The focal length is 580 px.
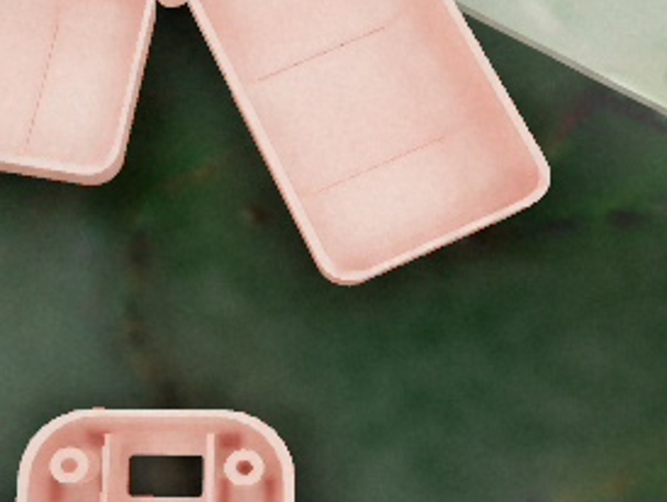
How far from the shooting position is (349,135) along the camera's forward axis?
11.7cm

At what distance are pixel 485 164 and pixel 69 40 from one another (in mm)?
82

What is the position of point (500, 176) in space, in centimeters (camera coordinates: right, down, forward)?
(2.8, -1.1, 11.6)

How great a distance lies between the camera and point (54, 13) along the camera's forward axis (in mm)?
116

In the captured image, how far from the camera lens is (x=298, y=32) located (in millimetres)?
123

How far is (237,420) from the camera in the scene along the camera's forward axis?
0.08m

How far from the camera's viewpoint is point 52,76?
4.41 inches

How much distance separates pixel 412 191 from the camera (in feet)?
0.38

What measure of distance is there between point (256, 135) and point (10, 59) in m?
0.05

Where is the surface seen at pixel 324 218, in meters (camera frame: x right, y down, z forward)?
(-0.003, -0.005, 0.110)

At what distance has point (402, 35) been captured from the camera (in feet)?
0.41

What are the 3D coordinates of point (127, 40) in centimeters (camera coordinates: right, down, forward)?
(-4.1, -4.0, 11.7)

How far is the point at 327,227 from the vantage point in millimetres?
109

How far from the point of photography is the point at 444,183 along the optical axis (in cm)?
11.6
